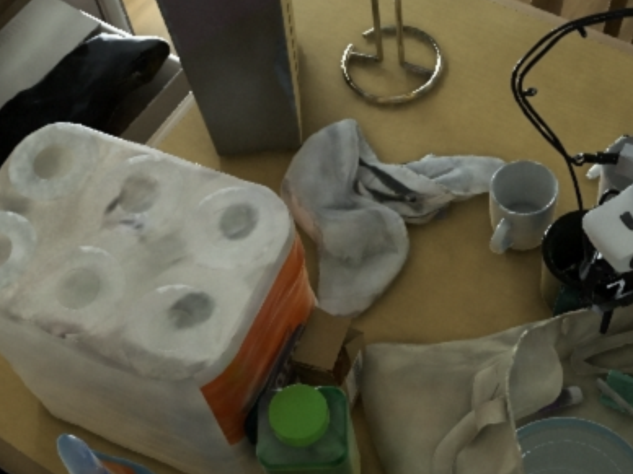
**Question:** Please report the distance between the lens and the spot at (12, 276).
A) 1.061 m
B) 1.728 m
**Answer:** A) 1.061 m

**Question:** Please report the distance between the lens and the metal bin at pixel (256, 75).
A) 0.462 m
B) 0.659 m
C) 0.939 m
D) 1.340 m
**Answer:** D) 1.340 m

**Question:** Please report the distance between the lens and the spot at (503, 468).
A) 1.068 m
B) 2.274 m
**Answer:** A) 1.068 m

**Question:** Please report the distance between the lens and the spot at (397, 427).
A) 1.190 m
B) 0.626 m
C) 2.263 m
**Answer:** A) 1.190 m

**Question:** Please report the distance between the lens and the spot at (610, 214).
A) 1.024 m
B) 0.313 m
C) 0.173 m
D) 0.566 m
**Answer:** A) 1.024 m

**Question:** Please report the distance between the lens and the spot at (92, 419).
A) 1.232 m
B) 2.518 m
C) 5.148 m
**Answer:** A) 1.232 m

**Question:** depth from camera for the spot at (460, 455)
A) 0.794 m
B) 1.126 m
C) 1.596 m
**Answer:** B) 1.126 m

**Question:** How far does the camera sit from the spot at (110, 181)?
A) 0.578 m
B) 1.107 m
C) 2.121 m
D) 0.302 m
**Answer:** B) 1.107 m

